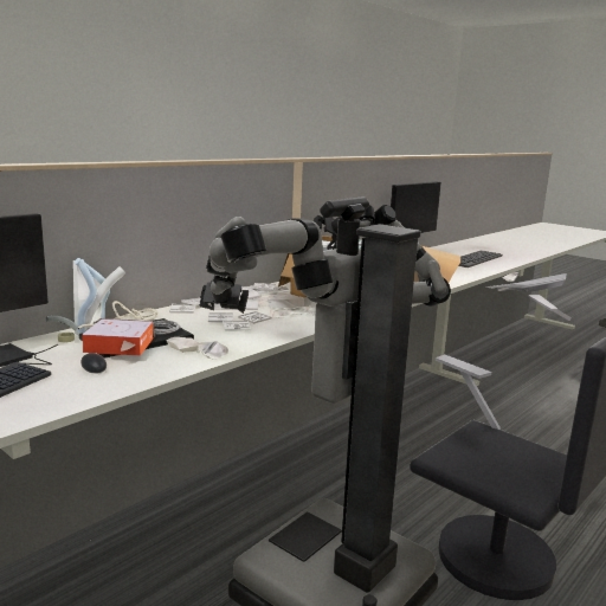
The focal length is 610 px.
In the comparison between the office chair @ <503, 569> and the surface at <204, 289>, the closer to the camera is the surface at <204, 289>.
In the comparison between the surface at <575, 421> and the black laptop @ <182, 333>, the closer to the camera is the surface at <575, 421>.
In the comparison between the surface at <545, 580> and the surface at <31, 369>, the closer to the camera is the surface at <31, 369>.
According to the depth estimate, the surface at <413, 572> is 1.9 metres from the camera.
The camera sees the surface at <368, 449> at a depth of 1.7 metres.
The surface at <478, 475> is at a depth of 1.9 metres.
